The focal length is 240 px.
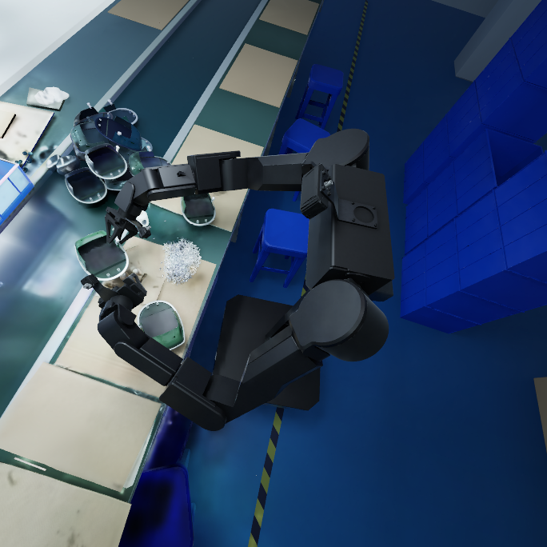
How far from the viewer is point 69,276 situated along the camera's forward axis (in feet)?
2.528

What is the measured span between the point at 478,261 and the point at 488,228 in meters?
0.207

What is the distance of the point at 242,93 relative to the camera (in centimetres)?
161.6

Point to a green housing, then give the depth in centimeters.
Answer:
[113, 265], 70.4 centimeters

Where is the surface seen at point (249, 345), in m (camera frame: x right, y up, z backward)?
(-0.158, -0.446, -1.301)

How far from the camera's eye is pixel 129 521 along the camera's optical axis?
2.016ft

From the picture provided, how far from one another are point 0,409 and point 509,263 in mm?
2236

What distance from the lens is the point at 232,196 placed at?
1.168 m

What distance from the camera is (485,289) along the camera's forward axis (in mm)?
1621

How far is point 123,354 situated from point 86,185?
0.883 metres

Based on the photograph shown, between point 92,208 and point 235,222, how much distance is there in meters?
0.617

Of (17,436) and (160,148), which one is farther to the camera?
(160,148)

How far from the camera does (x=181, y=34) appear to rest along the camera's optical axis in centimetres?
184.9

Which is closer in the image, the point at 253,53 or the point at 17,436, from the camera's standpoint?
the point at 17,436

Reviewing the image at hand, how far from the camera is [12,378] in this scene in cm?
54.2

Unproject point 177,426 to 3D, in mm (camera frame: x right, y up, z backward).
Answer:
(-480, -772, -966)

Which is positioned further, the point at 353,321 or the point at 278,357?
the point at 278,357

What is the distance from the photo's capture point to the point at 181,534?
2.124 feet
